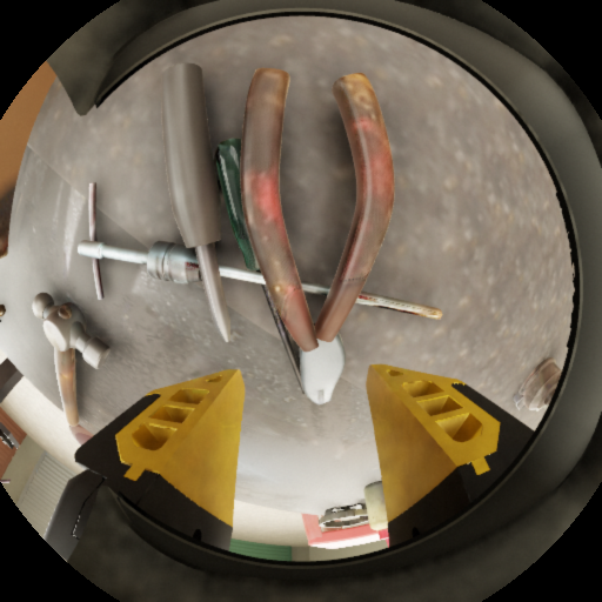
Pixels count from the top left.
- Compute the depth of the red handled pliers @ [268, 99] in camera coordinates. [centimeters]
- about 6.9 cm
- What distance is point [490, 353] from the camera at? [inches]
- about 6.9 in
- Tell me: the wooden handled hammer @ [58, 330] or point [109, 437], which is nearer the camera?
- point [109, 437]
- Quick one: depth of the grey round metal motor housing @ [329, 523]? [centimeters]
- about 33.7 cm
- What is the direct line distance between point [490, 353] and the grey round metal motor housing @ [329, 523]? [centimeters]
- about 44.6 cm
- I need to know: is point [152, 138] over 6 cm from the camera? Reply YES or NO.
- YES
